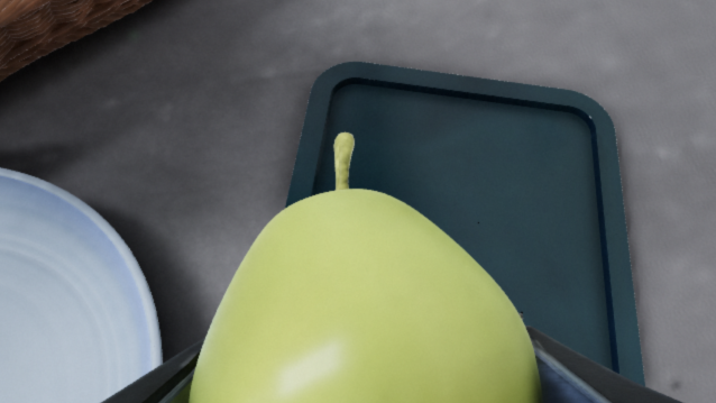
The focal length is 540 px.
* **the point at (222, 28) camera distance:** 31 centimeters
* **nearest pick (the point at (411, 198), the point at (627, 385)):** the point at (627, 385)
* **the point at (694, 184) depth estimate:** 27 centimeters
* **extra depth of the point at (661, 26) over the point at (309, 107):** 5 centimeters
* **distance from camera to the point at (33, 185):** 23 centimeters
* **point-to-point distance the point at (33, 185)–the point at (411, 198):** 16 centimeters
